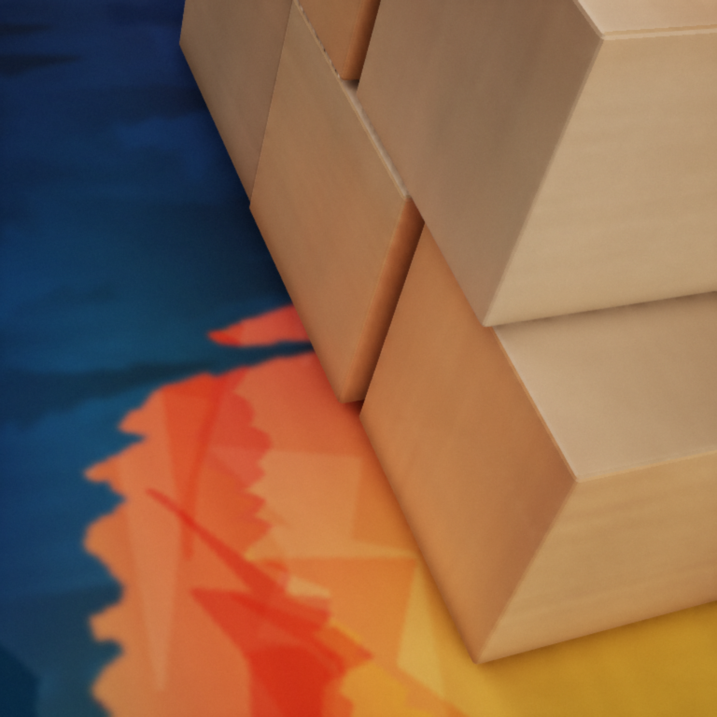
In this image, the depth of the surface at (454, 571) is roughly 25.9 centimeters.
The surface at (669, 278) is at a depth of 24.0 centimeters.
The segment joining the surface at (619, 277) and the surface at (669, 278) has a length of 1.1 centimeters.
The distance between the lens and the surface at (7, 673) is 23.8 centimeters.
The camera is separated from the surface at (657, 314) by 24.2 centimeters.
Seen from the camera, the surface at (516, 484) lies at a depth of 23.2 centimeters.
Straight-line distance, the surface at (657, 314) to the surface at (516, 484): 4.0 centimeters.
